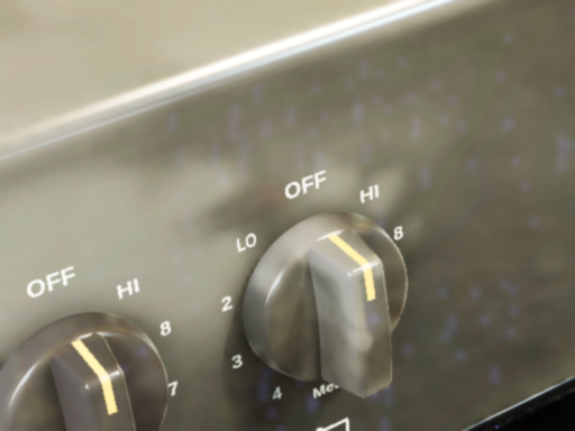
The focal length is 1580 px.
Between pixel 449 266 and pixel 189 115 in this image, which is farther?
pixel 449 266

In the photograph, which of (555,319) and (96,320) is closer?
(96,320)

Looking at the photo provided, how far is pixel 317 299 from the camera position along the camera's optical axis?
41.3 cm

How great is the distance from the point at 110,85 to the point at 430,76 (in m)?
0.092

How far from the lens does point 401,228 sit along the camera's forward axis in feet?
1.433

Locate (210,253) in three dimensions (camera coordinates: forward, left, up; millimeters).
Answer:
(405, 20, -10)

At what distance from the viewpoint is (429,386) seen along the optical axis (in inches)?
18.35

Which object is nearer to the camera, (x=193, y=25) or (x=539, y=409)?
(x=193, y=25)

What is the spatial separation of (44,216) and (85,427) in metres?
0.051

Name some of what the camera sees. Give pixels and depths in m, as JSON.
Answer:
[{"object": "stove knob", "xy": [355, 291], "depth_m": 0.399}]

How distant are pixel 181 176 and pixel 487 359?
132 millimetres

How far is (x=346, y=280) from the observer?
399 millimetres

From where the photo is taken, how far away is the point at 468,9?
42.1 centimetres

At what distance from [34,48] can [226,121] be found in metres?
0.050

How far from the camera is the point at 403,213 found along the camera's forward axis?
43.5 cm

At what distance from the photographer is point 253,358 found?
0.426 metres

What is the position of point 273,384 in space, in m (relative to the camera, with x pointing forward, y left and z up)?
(0.433, 0.004, -0.046)

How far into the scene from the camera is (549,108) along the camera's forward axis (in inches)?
17.73
